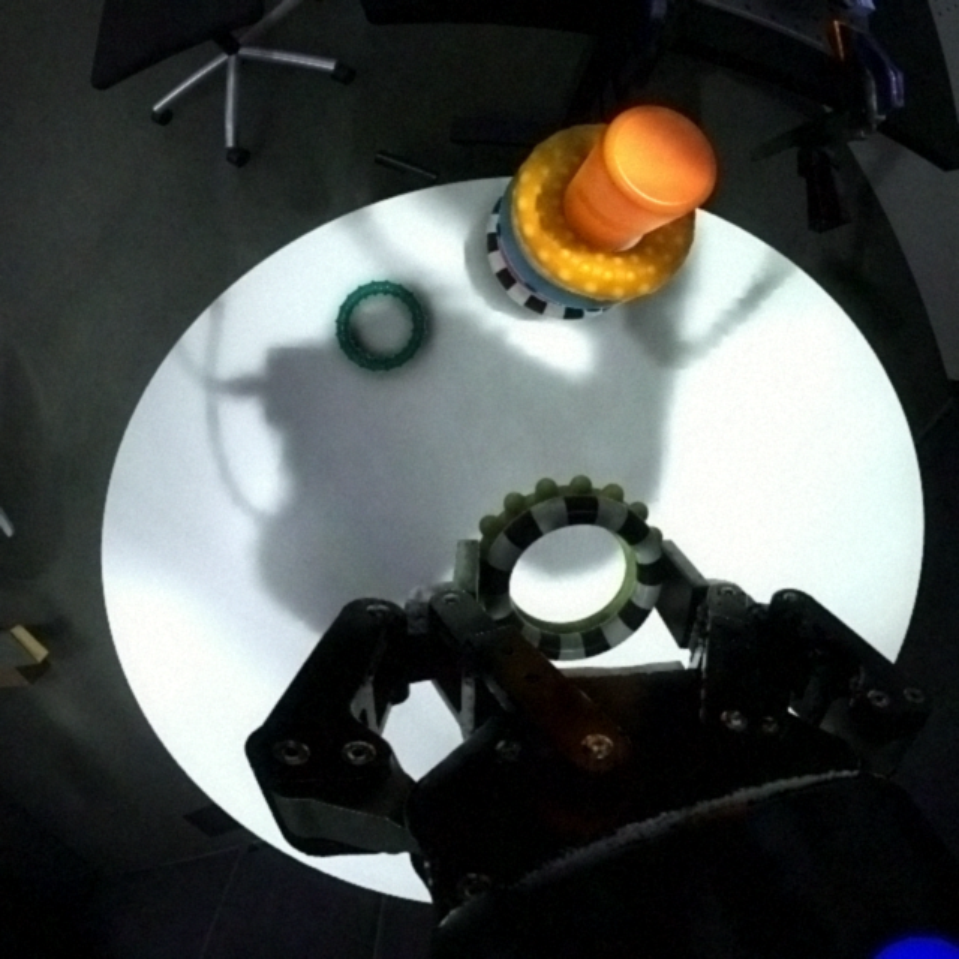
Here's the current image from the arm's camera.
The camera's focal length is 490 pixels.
In this wrist-cam shot, is the dark green ring at <342, 316> on the left or the right side of the fingers?
left
Would the tool's pointing direction hit within 2 inches of the yellow ring at <537, 234>? (Y/N)
N
Moving forward 13 inches along where it's aimed, does the hand stay short of the dark green ring at <342, 316>? (Y/N)
N
Let me know the depth of the yellow ring at <537, 234>.
7.5 inches
